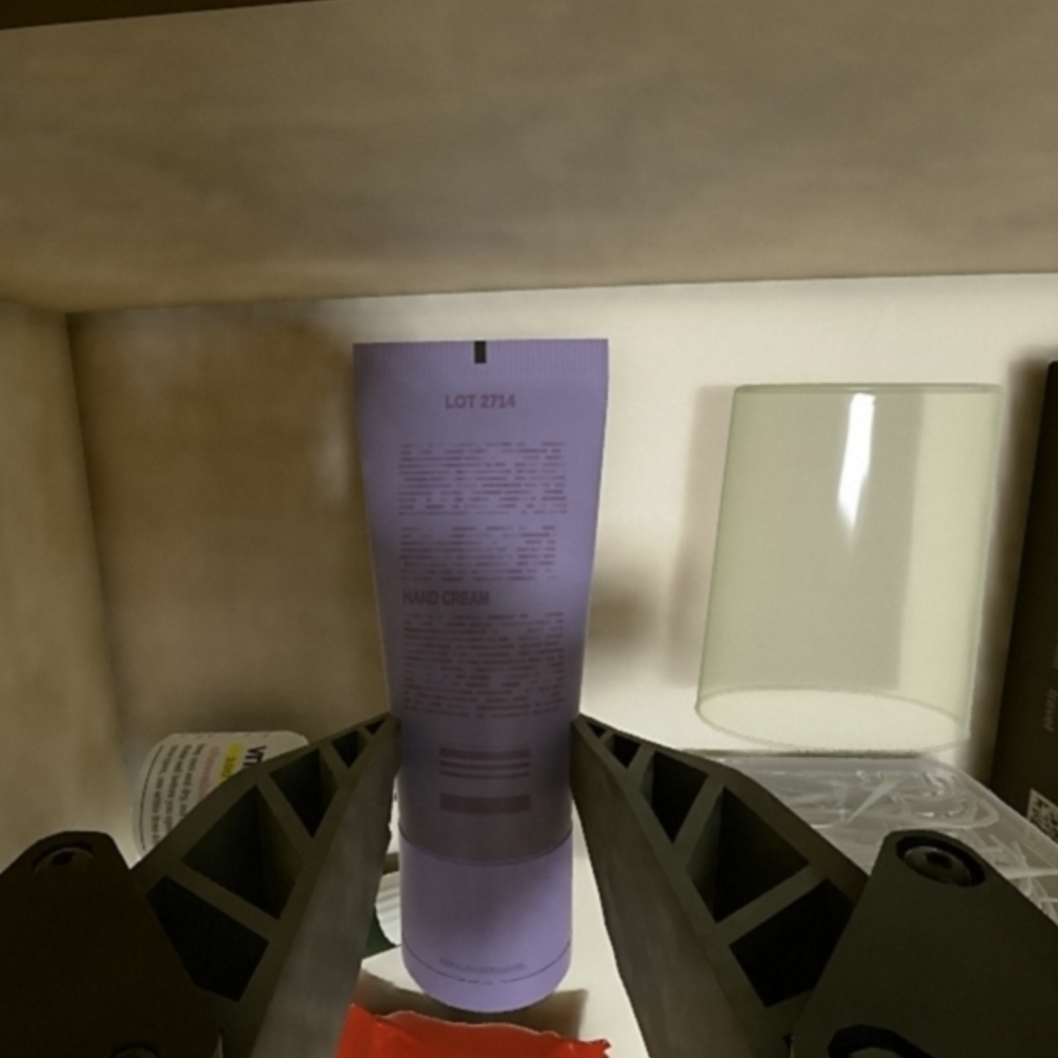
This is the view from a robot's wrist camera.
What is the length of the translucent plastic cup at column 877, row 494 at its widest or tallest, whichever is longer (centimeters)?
approx. 7.1 cm
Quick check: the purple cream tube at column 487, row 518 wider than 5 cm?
no
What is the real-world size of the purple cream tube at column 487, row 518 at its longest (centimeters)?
approx. 8.4 cm
